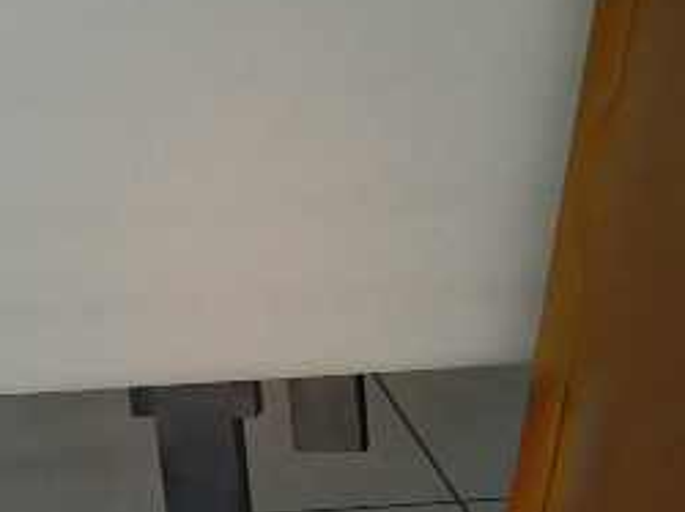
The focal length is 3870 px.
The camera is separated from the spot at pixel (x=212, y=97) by 34.4 centimetres.
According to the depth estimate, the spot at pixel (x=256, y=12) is 34.2 centimetres from the camera.
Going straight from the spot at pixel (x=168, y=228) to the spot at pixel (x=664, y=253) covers 4.6 centimetres.
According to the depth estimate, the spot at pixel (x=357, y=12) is 34.5 centimetres from the camera.
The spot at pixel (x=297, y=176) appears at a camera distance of 35.0 centimetres.
